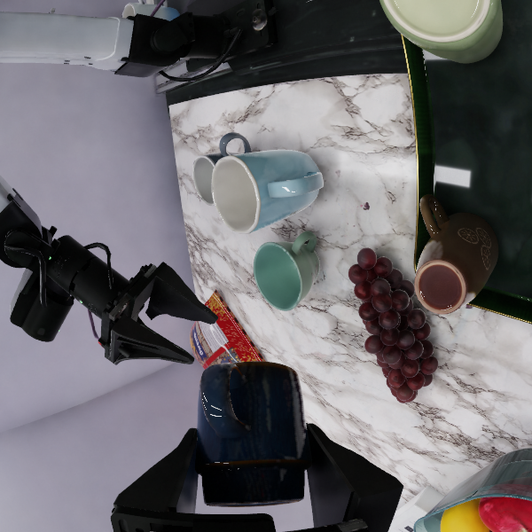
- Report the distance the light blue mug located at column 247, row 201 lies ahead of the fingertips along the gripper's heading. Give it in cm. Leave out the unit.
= 17.7
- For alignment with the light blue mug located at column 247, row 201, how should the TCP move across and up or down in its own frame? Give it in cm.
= right: 1.1; up: 20.1
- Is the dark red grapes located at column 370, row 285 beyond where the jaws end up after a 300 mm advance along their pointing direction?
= no
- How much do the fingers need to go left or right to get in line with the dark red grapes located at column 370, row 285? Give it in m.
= right: 0.130
